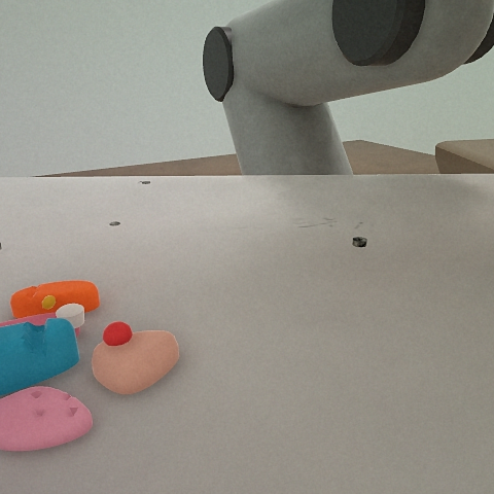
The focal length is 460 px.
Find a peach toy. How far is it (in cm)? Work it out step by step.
Pixel: (136, 353)
Endpoints: (93, 351), (170, 368)
Size in pixels = sqrt((170 - 93)^2 + (368 - 351)^2) = 79 px
Physical size ≈ 3.2 cm
Distance = focal length * physical size / size in pixels = 460 * 3.2 / 79 = 18.6 cm
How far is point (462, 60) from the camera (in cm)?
45.9
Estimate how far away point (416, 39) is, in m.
0.429
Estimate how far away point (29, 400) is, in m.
0.174
